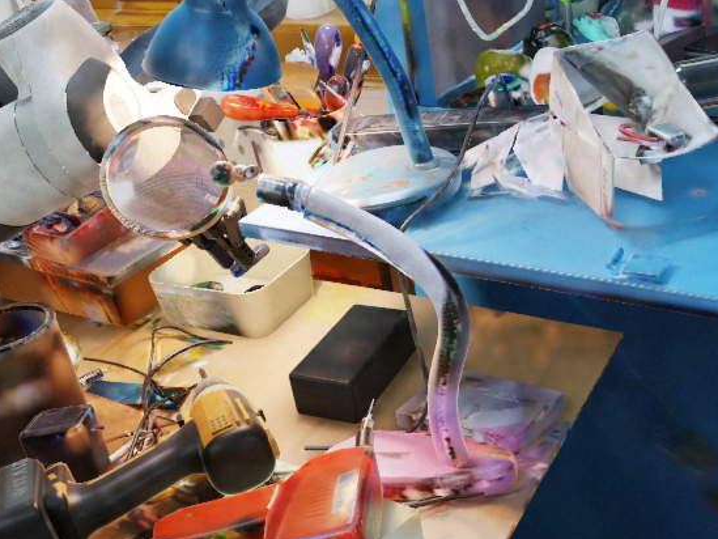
> Find the depth of the blue desk lamp seen at column 213, row 58.
A. 0.798 meters B. 1.696 meters
A.
> Find the depth of the surface at column 215, row 343.
A. 1.839 meters B. 3.253 meters C. 5.752 meters D. 1.040 meters
D.
> Which object, the surface at column 403, row 317 or the red-orange soldering gun seen at column 328, row 527, has more distance to the camera?
A. the red-orange soldering gun seen at column 328, row 527 B. the surface at column 403, row 317
B.
> Depth to the surface at column 212, row 144, please.
A. 1.635 meters B. 0.780 meters
B.
> How far does the camera sit from the surface at column 280, row 306?
A. 2.261 meters B. 3.274 meters C. 1.079 meters D. 1.562 meters
C.
> Could you estimate how far the surface at column 629, row 52 is from the camera?
A. 0.814 meters B. 3.405 meters C. 0.398 meters D. 1.665 meters
A.
